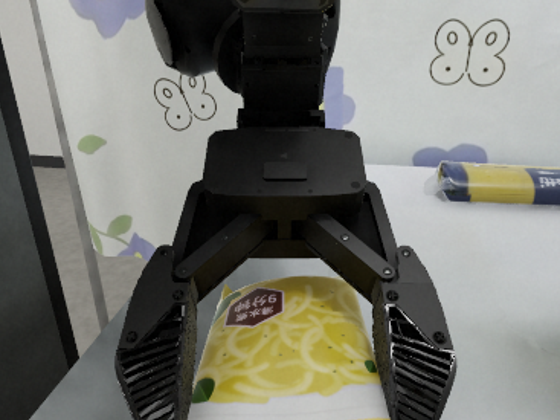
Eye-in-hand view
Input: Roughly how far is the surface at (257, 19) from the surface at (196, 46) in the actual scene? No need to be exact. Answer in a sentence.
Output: The 3D distance between the surface at (257, 19) and the surface at (196, 46) comes to 12 centimetres.
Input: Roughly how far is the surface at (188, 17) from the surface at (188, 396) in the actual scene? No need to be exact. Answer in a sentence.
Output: The 3D distance between the surface at (188, 17) and the surface at (188, 396) comes to 25 centimetres.
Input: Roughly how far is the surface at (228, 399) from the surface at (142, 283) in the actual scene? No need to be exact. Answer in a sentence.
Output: The 3D distance between the surface at (228, 399) and the surface at (142, 283) comes to 6 centimetres.
